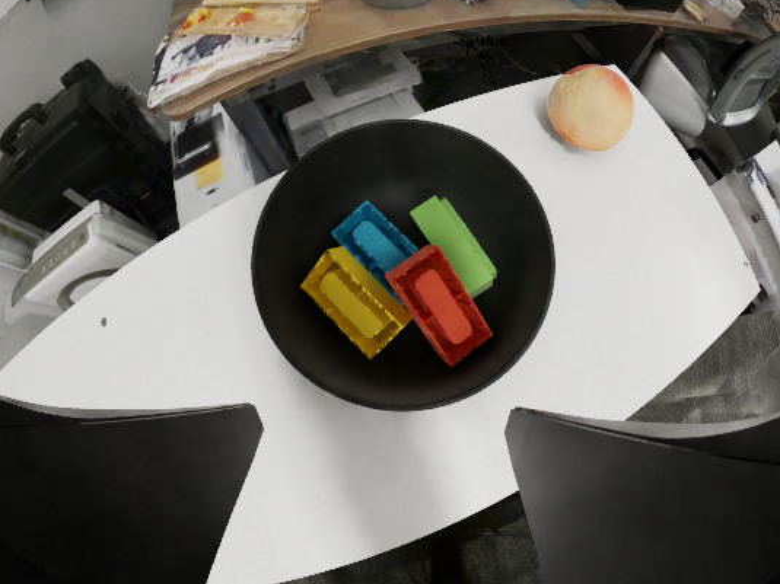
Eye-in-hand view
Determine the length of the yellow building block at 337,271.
64 millimeters.
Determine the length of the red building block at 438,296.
66 millimeters.
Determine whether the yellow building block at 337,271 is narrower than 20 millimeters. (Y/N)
N.
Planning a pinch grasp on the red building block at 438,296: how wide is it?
34 millimeters.
